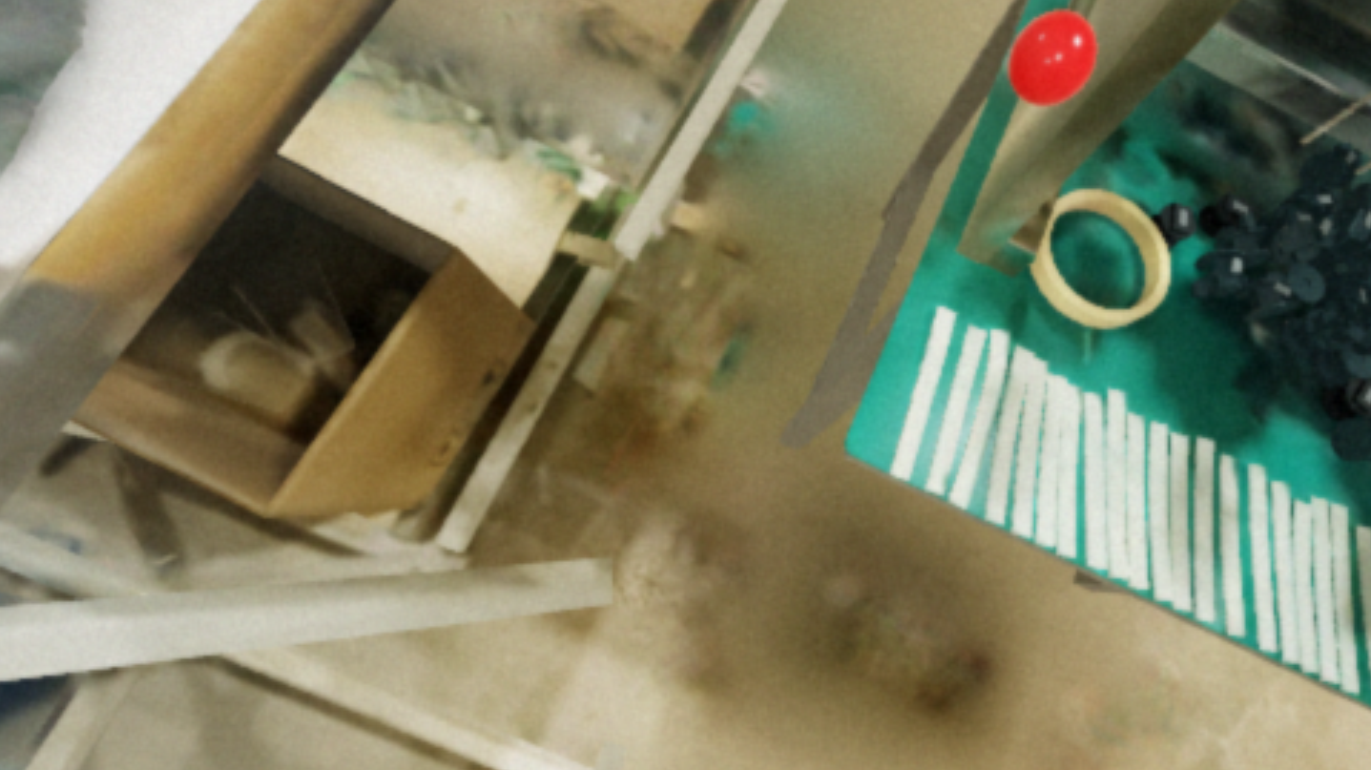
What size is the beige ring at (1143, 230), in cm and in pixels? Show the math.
Real size ~ 9.6 cm
Opposite edges: (1044, 231), (1164, 291)
Size in the image = sqrt((1164 - 1044)**2 + (291 - 231)**2) = 134 px
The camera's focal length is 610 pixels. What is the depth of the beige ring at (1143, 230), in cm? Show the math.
Depth = focal length * real size / size in the image = 610 * 9.6 / 134 = 43.7 cm
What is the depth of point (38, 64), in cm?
23.5
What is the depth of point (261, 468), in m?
0.681
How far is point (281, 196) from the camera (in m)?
0.919
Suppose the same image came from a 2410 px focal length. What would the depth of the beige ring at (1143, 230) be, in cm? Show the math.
Depth = focal length * real size / size in the image = 2410 * 9.6 / 134 = 172.7 cm
